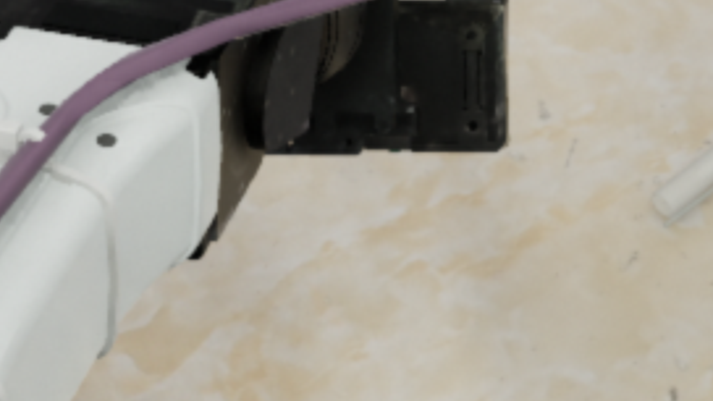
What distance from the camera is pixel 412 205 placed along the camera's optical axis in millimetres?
1131

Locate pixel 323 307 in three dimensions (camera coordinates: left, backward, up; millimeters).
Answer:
(13, -1105, -43)

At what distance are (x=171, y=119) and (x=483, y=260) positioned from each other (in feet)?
1.435

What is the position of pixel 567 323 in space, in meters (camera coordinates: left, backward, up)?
(-0.083, -1.094, -0.048)

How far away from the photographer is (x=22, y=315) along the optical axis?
0.617 meters

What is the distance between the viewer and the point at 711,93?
3.791ft

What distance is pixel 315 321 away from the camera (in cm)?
110.2

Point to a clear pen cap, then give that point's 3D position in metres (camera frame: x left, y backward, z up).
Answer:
(682,184), at (-0.130, -1.114, 0.006)

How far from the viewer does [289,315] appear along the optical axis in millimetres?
1104

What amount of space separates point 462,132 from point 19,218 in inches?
11.81

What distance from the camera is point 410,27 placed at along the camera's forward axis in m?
0.916

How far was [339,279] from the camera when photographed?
3.651 feet

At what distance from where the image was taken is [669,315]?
1.094 meters

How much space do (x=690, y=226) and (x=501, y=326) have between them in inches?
3.48
